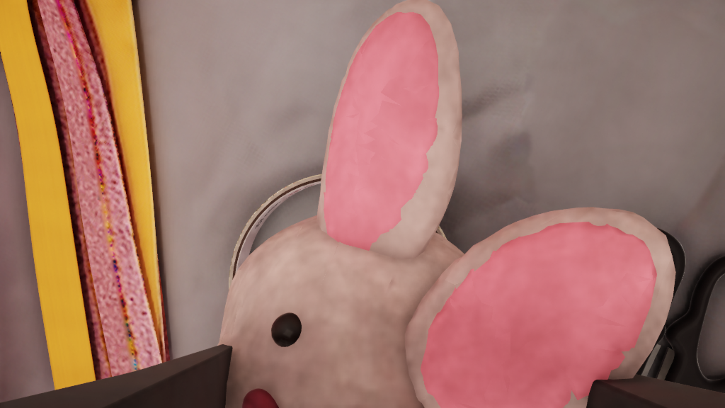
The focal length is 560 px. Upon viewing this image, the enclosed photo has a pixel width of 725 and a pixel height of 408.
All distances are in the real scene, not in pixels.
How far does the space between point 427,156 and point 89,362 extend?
179 mm

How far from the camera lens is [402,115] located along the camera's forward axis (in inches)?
3.57

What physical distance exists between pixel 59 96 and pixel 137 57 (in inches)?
1.36

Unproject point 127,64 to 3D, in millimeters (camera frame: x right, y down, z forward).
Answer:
(-87, -52, 209)

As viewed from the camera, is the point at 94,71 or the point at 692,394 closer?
the point at 692,394

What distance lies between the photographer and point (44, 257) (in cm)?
21.2

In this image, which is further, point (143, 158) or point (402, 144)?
point (143, 158)

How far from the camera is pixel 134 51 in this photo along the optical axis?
0.684 ft

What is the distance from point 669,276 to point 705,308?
14.1 centimetres

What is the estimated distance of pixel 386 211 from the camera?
94 millimetres

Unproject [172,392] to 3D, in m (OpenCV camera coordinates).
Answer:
(-0.024, 0.024, 0.071)

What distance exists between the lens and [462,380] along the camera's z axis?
0.078 m

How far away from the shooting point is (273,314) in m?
0.096

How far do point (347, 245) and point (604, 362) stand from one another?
45mm

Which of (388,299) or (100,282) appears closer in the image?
(388,299)

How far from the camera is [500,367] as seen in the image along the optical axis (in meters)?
0.074

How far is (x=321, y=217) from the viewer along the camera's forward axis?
103 mm
